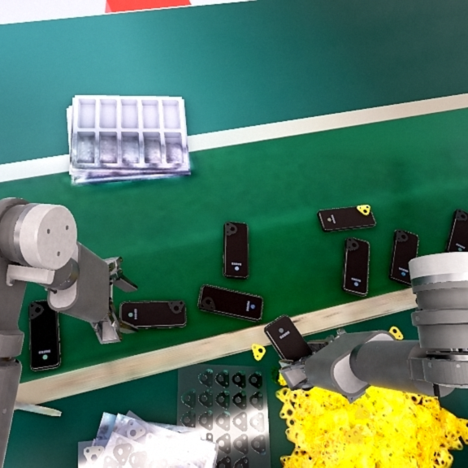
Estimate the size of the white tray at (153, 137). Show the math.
True size ≈ 23.1 cm
Edge pixels: (70, 134), (186, 134)
Apparent size = 186 - 70 = 116 px
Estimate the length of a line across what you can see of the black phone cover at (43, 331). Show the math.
True size ≈ 11.4 cm
Edge pixels: (42, 300), (45, 369)
Apparent size = √((45 - 42)² + (369 - 300)²) = 69 px
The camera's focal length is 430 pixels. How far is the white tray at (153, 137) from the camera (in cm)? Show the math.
Distance from the camera = focal length × true size / apparent size = 430 × 23.1 / 116 = 85.6 cm
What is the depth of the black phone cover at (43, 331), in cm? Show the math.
Distance from the camera = focal length × true size / apparent size = 430 × 11.4 / 69 = 71.0 cm
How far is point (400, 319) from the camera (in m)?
0.786
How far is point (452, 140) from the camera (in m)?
0.980
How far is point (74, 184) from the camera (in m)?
0.838
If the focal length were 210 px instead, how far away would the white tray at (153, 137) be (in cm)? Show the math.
Distance from the camera = focal length × true size / apparent size = 210 × 23.1 / 116 = 41.8 cm
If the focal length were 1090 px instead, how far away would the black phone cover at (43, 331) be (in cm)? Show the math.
Distance from the camera = focal length × true size / apparent size = 1090 × 11.4 / 69 = 180.1 cm
